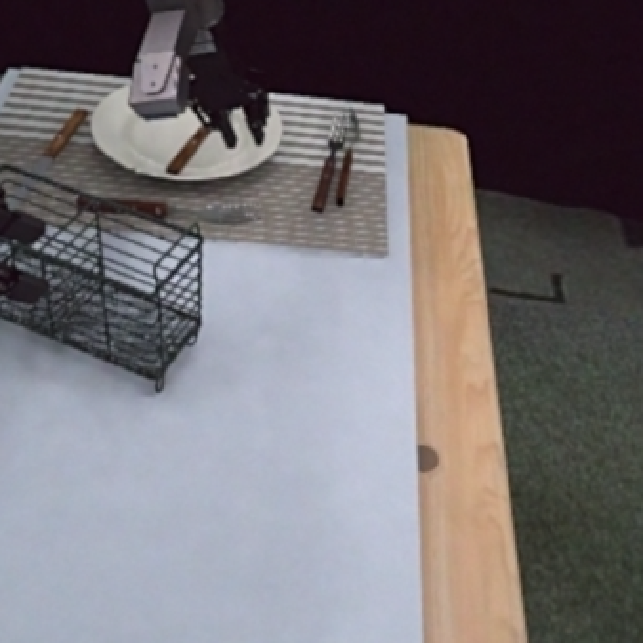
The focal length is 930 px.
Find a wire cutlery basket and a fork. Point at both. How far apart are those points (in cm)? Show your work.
Wire cutlery basket: at (140, 294), depth ≈ 72.0 cm
Fork: at (319, 207), depth ≈ 101.7 cm
Offset across the image ≈ 15.7 cm
Depth offset = 101.7 − 72.0 = 29.7 cm
Straight-line distance = √(offset across the image² + depth offset²) = √(15.7² + 29.7²) = 33.6 cm
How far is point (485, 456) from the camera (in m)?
0.83
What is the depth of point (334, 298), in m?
0.93
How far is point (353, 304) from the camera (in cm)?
92.9
